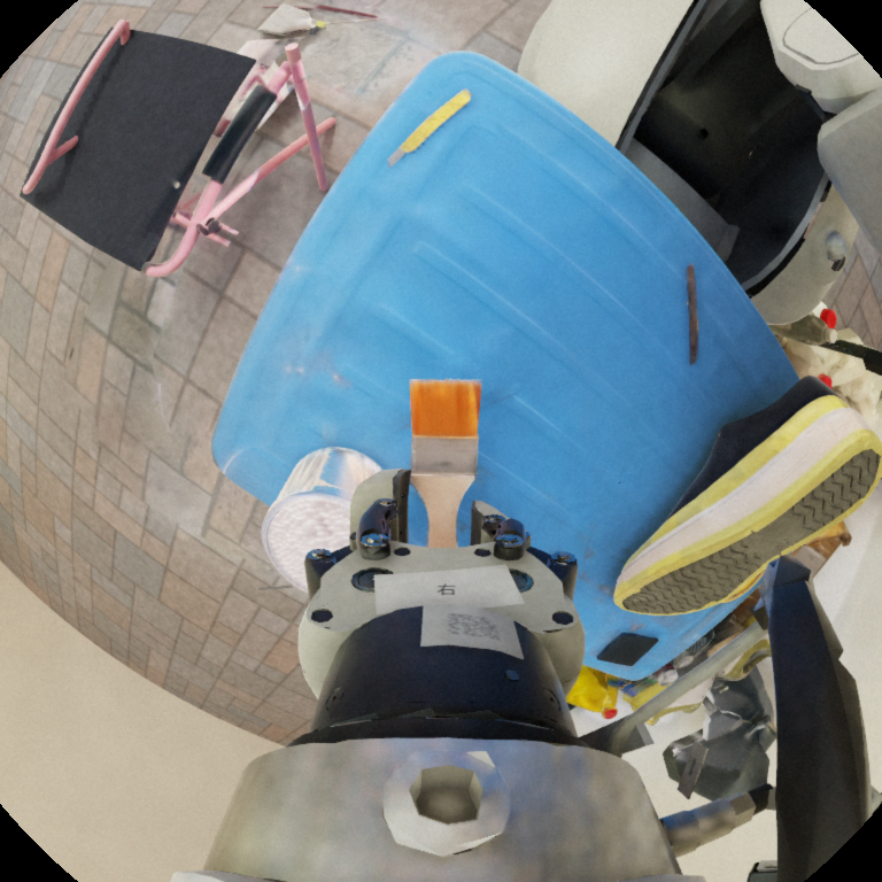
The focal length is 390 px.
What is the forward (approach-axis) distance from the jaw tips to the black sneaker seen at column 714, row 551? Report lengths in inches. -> Roughly 0.4 inches.
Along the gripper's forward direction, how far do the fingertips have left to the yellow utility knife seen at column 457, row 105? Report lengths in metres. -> Around 0.035 metres forward.
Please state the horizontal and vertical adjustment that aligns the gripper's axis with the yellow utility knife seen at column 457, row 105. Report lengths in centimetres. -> Move the gripper 1.0 centimetres right and 25.2 centimetres up.
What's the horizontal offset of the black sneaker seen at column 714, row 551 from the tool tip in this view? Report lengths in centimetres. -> My estimate is 19.5 centimetres right.
